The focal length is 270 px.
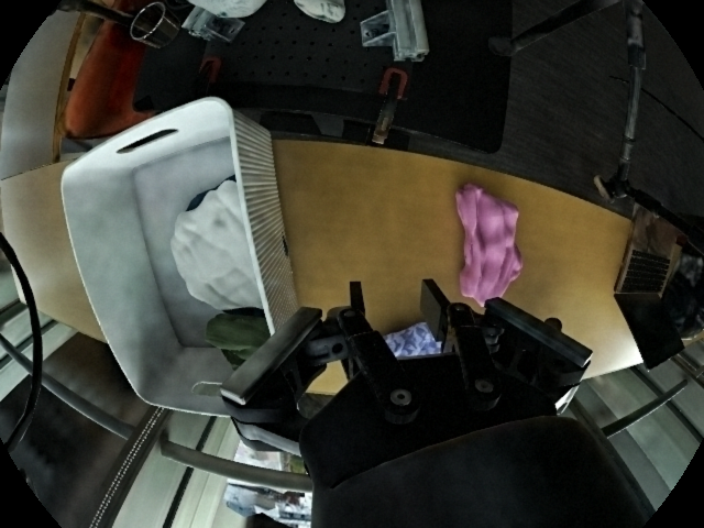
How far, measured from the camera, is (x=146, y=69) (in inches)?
10.82

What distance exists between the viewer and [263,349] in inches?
3.51

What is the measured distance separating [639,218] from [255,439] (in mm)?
774

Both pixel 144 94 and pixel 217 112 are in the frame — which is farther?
pixel 144 94

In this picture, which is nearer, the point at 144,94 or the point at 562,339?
the point at 562,339

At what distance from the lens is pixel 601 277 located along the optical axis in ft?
1.388

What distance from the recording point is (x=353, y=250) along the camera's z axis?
400 millimetres

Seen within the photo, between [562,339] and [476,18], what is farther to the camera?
[476,18]

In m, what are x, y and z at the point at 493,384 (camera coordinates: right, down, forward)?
(0.042, 0.036, 0.068)

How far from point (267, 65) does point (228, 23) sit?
108mm

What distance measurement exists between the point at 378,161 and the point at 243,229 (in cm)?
20.4

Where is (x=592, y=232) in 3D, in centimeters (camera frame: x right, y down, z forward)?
(48.4, -6.3, 39.0)

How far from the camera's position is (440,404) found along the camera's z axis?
7.1cm

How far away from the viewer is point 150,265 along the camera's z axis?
39.3 cm

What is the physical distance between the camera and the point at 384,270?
41.1 cm

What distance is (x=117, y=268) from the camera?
1.024 ft
